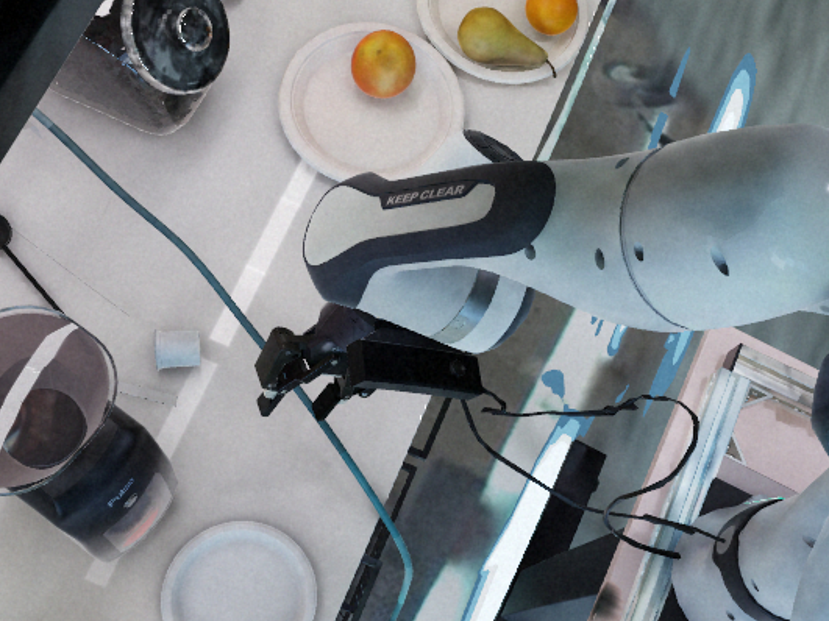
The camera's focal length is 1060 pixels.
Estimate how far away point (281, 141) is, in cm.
125.3
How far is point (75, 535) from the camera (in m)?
0.929
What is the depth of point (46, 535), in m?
1.087
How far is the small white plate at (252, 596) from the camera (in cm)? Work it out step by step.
True span ≈ 15.7 cm
Edges: (160, 599), (316, 599)
Apparent span = 316 - 160 = 156 px
Distance from the camera = focal length × true span / apparent span = 1060 × 15.7 / 156 = 106.7 cm
